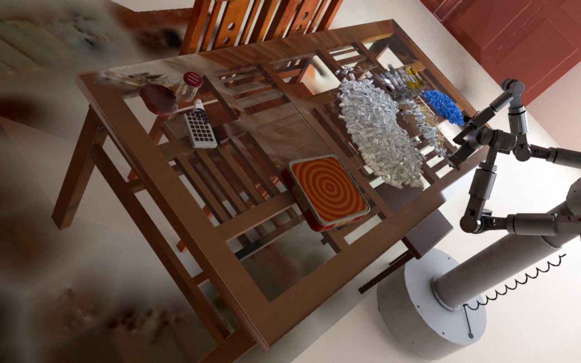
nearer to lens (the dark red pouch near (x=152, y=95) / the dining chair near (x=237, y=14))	dark red pouch
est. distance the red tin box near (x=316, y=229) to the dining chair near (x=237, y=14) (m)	0.85
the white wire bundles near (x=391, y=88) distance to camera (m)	2.29
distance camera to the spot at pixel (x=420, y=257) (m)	2.29
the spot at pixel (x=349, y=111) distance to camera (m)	2.05
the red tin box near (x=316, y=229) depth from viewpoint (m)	1.57
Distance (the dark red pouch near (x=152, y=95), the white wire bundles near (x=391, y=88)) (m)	1.17
